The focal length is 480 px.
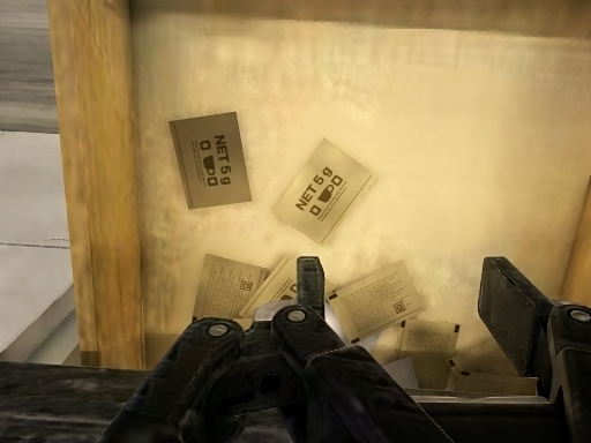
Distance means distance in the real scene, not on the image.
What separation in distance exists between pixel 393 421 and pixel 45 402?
200 millimetres

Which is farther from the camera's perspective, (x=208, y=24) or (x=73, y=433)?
(x=208, y=24)

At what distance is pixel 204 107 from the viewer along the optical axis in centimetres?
32.1

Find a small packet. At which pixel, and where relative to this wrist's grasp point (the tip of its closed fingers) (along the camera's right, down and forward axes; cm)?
[217, 288], offset (-9.3, 3.1, 19.1)

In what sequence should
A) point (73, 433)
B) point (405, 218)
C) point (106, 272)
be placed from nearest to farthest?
point (73, 433) < point (106, 272) < point (405, 218)

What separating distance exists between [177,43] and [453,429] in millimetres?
288

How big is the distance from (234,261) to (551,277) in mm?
231

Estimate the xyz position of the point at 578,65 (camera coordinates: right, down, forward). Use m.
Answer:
(0.179, -0.099, 0.307)

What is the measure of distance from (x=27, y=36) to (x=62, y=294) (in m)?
0.870

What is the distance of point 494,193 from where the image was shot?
1.097 ft

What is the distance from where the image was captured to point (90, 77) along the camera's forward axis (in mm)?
254

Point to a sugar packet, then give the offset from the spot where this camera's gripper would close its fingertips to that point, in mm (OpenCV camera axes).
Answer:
(337,193), offset (-6, -39, 166)

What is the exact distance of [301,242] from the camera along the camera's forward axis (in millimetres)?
349

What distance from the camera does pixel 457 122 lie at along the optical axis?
32.0 centimetres

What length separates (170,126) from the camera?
323 millimetres

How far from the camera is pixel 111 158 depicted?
0.289 metres

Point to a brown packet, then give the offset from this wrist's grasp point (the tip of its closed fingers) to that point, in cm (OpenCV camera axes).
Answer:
[418, 343], offset (5.8, 7.3, 20.2)

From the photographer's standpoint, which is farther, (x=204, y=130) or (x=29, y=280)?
(x=29, y=280)

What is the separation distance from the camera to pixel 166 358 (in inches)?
3.99

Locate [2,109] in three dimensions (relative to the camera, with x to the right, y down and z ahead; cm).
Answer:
(-62.6, -24.1, 103.7)
